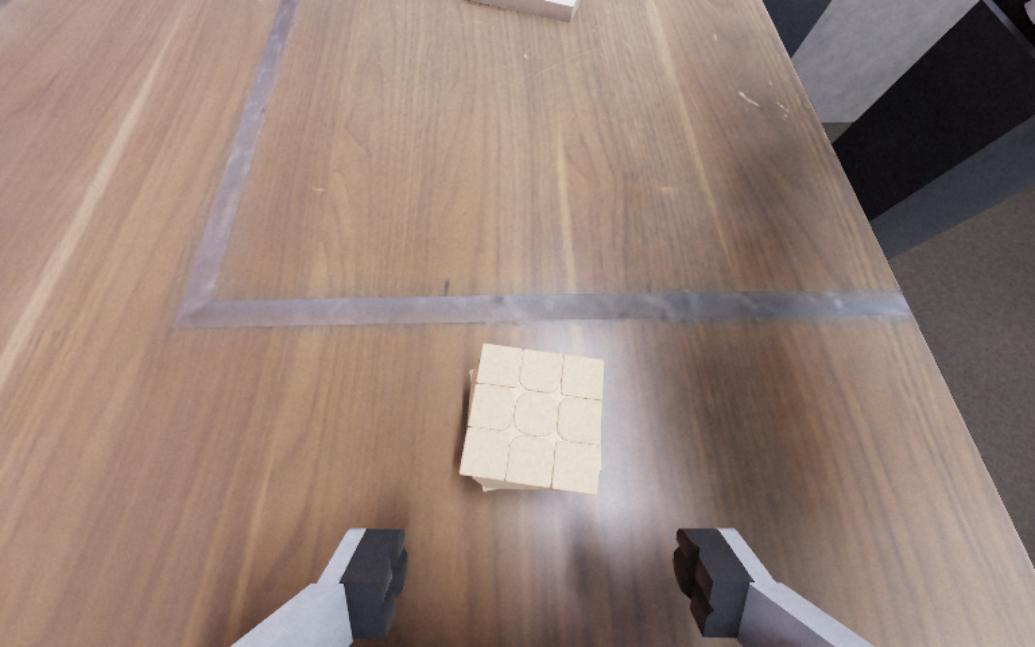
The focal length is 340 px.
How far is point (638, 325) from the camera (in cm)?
21.4
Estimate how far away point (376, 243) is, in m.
0.234
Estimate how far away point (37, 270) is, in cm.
22.5
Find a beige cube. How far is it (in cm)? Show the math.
Position in the image: (553, 444)
Edges: (529, 489), (543, 351)
Size in the image = sqrt((543 - 529)**2 + (489 - 351)**2) = 139 px
Real size ~ 5.5 cm
Distance = focal length * real size / size in the image = 340 * 5.5 / 139 = 13.5 cm
